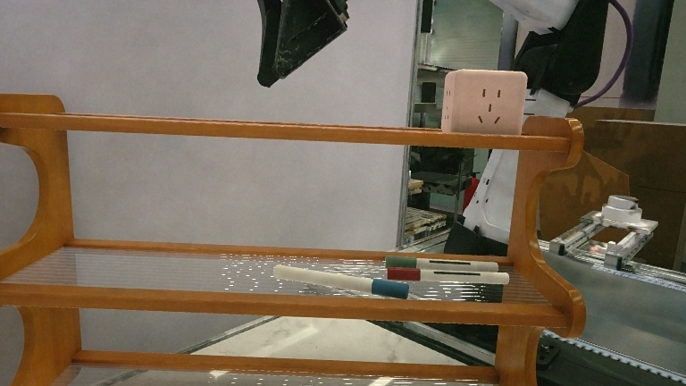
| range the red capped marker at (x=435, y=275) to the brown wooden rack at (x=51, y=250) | 14.9 inches |
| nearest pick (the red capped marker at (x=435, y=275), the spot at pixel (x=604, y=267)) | The red capped marker at (x=435, y=275) |
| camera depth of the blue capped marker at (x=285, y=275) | 16.8 inches |
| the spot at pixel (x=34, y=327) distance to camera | 17.9 inches |
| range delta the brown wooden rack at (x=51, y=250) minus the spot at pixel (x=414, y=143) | 3.4 inches |
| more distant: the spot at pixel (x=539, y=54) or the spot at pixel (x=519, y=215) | The spot at pixel (x=539, y=54) |
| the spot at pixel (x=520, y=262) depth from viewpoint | 18.8 inches |
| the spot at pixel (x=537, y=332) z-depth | 17.5 inches |
